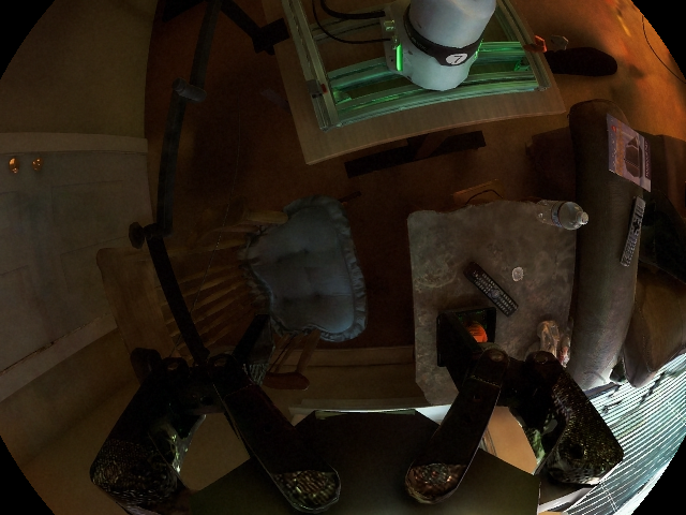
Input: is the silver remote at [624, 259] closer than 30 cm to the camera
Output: no
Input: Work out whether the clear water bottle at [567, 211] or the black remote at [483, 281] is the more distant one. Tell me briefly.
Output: I'd go with the black remote.
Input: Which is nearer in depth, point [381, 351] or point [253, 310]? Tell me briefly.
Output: Pretty sure it's point [253, 310].
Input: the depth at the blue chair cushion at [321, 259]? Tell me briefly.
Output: Around 83.3 cm.
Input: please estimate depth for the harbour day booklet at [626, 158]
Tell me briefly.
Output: Its depth is about 37.0 cm.
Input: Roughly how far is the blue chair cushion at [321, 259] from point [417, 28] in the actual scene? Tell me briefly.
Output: Somewhere around 67.8 cm.
